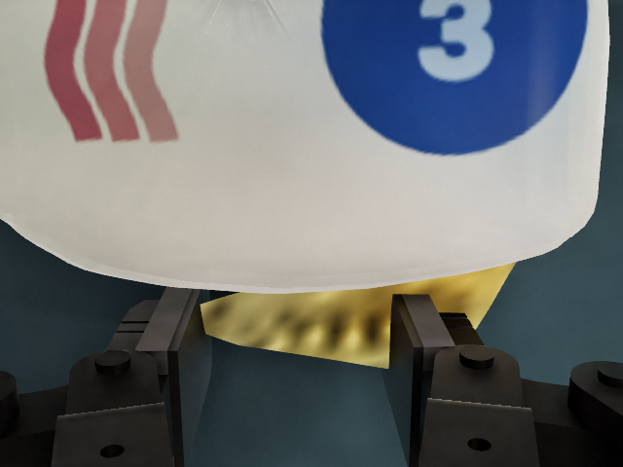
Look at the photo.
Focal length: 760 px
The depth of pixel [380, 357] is 14.5 cm.
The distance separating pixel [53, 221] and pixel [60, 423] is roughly 4.2 cm.
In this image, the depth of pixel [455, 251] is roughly 11.2 cm.
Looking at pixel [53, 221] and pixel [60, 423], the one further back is pixel [53, 221].
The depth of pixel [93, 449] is 8.0 cm.
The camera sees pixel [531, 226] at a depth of 11.0 cm.
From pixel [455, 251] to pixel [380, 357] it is 4.0 cm.
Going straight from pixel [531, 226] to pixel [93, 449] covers 6.7 cm.
